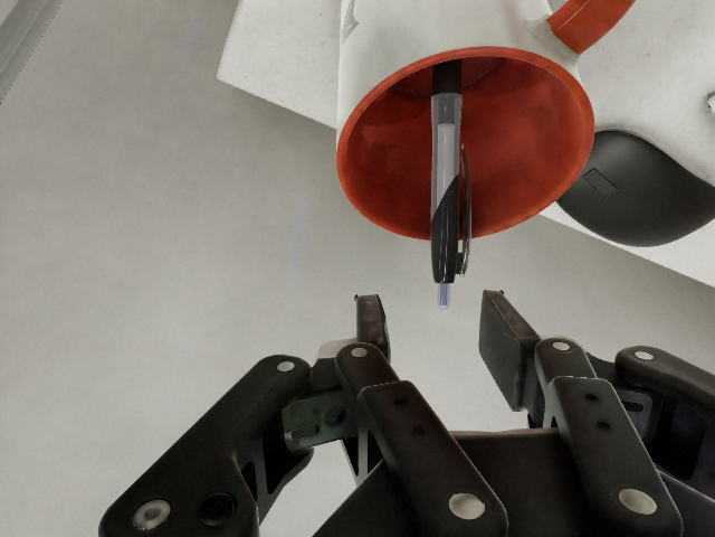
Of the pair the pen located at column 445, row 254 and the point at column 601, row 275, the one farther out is the point at column 601, row 275.
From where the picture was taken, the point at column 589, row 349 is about 0.396 metres away.
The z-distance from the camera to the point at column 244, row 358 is 0.255 metres.
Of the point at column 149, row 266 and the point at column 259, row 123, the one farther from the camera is the point at column 259, row 123.
